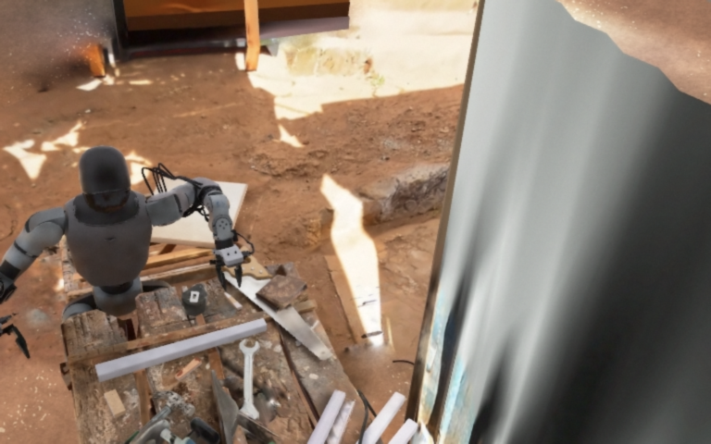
Input: Can you tell how far the black tape measure at column 193, row 301 is from the camera?
Output: 1.97 meters.
Input: What is the Euclidean distance between the black tape measure at column 193, row 301 and the white profile at column 181, row 347?
Output: 0.15 meters.
Input: how far is it the brown wooden batten at column 159, row 339 to the white leg at column 333, row 411
Output: 0.50 meters.
Input: depth of the white profile at column 181, row 347
Output: 1.87 meters.
Input: What's the depth of the point at column 57, row 210 in this frame?
Output: 1.79 meters.
